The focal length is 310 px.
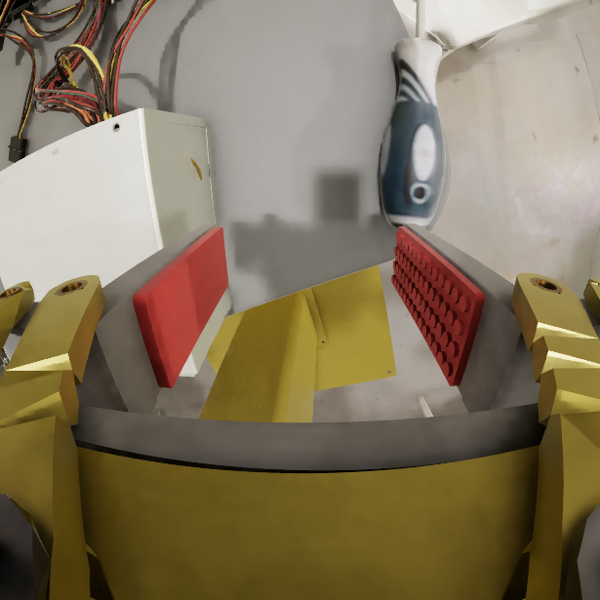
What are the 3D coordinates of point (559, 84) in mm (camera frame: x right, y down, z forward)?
(838, -739, 610)

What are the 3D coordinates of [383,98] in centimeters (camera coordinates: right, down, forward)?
(5.2, -13.1, 17.0)

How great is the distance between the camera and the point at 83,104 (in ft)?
0.367

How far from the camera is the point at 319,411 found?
1.304m

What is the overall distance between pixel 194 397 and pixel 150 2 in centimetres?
142.2

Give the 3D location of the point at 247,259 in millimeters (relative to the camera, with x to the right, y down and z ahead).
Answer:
(-39, -30, 230)

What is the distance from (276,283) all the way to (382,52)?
183 mm

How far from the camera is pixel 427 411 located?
44.61 inches

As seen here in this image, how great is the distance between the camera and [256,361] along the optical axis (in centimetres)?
51.0

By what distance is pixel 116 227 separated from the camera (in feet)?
0.433

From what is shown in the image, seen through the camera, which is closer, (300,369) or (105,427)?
(105,427)

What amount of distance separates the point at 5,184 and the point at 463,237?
3.496 feet

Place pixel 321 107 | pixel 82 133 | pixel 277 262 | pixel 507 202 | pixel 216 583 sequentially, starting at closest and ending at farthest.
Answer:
pixel 216 583 → pixel 82 133 → pixel 321 107 → pixel 277 262 → pixel 507 202

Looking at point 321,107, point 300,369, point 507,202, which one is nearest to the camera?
point 321,107

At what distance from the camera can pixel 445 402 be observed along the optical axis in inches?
48.77

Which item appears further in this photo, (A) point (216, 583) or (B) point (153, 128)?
(B) point (153, 128)

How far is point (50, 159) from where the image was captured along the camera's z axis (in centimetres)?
11.6

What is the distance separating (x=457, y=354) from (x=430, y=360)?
120.5 centimetres

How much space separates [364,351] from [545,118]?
97.4cm

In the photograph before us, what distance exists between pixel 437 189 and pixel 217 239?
0.132 meters

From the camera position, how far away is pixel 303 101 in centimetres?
17.6

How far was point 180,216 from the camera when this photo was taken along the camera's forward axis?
155 mm
